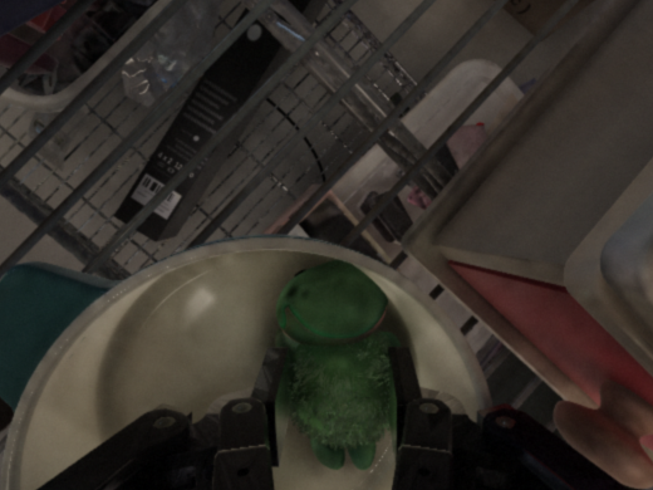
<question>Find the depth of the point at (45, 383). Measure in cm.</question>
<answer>11.5</answer>
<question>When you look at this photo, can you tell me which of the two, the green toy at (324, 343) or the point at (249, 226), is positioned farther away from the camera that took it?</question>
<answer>point at (249, 226)</answer>
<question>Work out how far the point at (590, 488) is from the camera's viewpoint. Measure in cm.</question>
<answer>9.5</answer>
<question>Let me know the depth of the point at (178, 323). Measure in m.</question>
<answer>0.174</answer>
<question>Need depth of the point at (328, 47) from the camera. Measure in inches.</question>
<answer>7.1</answer>
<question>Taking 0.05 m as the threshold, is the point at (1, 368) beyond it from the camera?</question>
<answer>yes</answer>
